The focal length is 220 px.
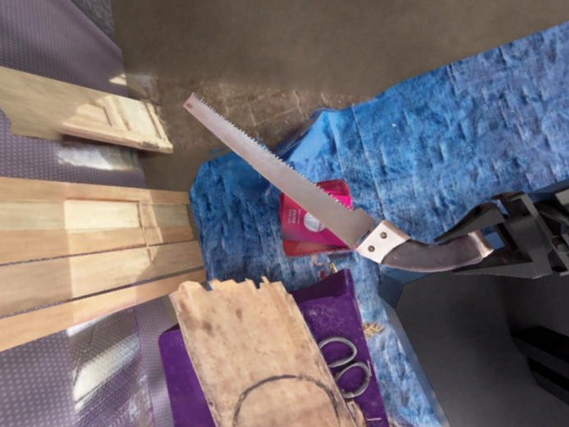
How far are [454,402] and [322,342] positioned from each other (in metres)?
0.56

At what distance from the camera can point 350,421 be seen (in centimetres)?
38.6

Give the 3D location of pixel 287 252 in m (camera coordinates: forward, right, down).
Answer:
(0.753, 0.007, 0.132)

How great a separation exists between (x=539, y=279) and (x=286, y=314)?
2.567 ft

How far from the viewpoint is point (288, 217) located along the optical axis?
0.76 m

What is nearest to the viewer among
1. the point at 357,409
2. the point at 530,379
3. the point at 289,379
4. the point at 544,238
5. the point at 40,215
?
the point at 544,238

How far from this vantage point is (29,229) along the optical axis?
0.56 metres

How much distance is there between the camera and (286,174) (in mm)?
385

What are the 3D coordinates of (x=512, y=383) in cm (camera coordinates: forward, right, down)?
(65.3, 64.7, 48.7)

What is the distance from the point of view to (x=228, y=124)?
1.358 ft

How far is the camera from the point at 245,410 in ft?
1.29

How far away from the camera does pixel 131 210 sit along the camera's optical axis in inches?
33.29

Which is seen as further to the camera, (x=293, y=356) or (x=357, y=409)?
(x=357, y=409)

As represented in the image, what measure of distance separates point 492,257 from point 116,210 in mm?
1024

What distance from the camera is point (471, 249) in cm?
32.3

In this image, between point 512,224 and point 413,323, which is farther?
point 413,323

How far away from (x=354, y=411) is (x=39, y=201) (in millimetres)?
935
